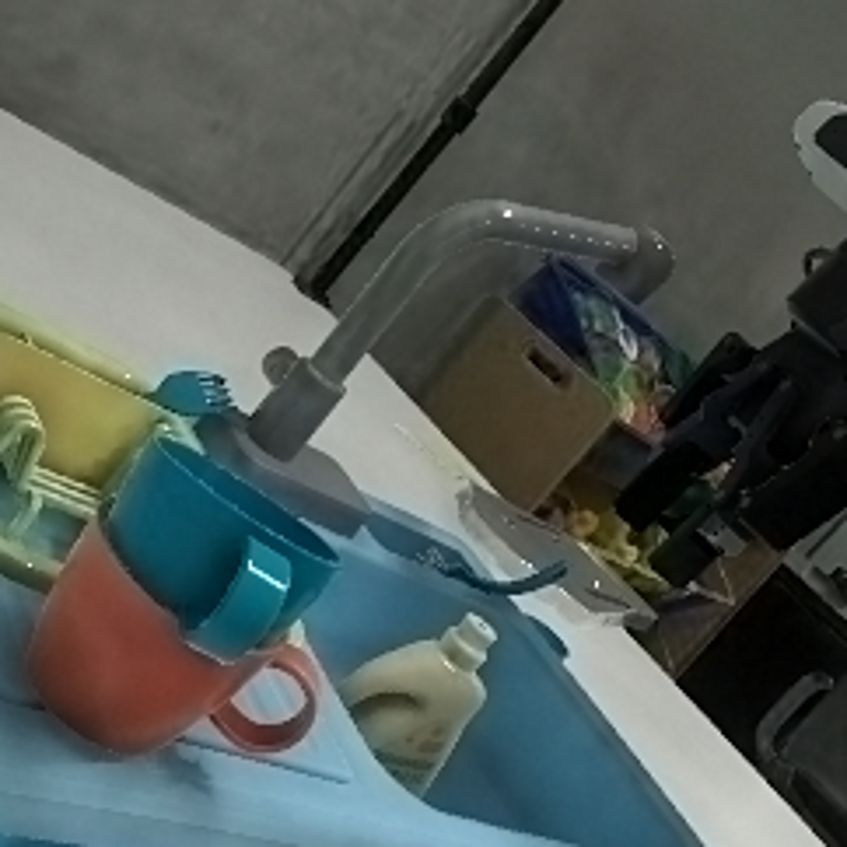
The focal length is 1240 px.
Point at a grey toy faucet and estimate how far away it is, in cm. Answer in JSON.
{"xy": [285, 453], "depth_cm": 53.5}
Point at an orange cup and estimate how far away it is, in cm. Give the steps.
Location: (124, 694)
Opposite edges: (56, 582), (270, 752)
Span in the image = √((270 − 56)² + (752 − 582)²) = 273 px
Physical span ≈ 6.9 cm
Depth = focal length × physical span ÷ span in the image = 1240 × 6.9 ÷ 273 = 31.3 cm
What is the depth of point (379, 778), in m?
0.389
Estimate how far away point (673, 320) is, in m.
2.301
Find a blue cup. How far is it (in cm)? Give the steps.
Location: (176, 495)
Opposite edges: (121, 490), (297, 621)
Span in the image = √((297 − 121)² + (621 − 490)²) = 219 px
Physical span ≈ 5.2 cm
Depth = focal length × physical span ÷ span in the image = 1240 × 5.2 ÷ 219 = 29.4 cm
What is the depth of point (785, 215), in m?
2.301
